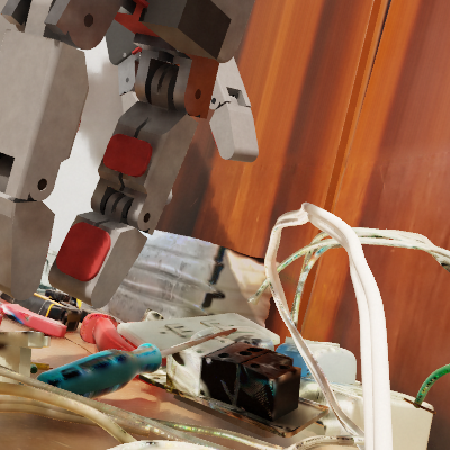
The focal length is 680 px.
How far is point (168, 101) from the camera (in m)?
0.393
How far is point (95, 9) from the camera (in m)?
0.309
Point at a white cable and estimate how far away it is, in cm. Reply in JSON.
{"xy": [326, 439], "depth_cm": 27.8}
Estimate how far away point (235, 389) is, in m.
0.380
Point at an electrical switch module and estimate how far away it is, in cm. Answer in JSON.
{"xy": [206, 379], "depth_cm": 39.1}
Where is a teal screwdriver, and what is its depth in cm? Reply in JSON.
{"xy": [105, 370], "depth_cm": 33.6}
